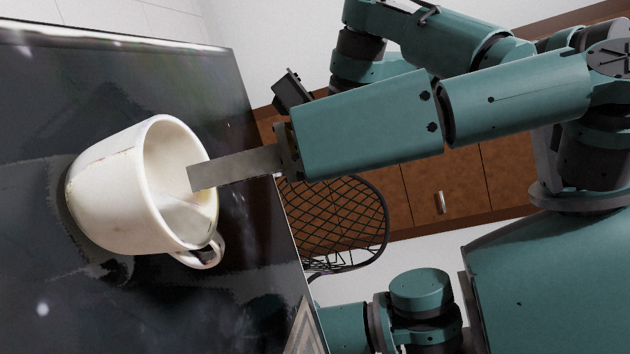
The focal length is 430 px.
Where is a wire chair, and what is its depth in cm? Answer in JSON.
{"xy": [355, 177], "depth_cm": 165.8}
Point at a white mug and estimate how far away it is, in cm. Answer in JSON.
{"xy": [129, 192], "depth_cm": 23.5}
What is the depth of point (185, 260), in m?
0.316
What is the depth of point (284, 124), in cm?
25.7
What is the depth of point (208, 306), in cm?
38.6
